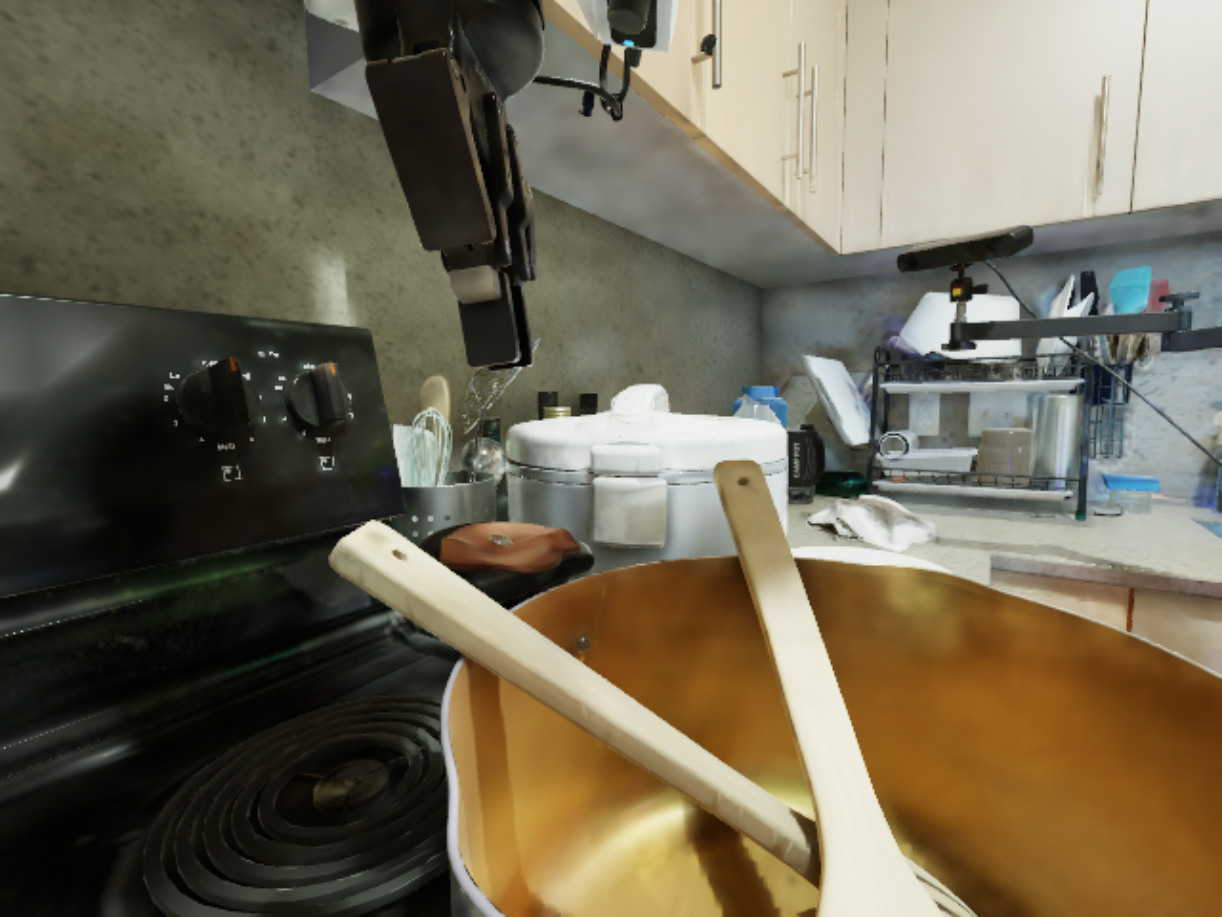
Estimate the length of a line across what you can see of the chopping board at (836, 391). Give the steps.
Actual span ≈ 24.3 cm
Endpoints: (817, 357), (865, 443)
Span in the image = √((865 − 817)² + (443 − 357)²) = 98 px
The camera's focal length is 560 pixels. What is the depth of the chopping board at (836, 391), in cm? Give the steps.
Depth = focal length × actual span / span in the image = 560 × 24.3 / 98 = 138.9 cm
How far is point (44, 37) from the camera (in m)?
0.419
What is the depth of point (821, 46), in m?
1.101
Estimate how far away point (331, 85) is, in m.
0.571
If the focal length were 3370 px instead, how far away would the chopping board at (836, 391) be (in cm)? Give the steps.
Depth = focal length × actual span / span in the image = 3370 × 24.3 / 98 = 835.6 cm
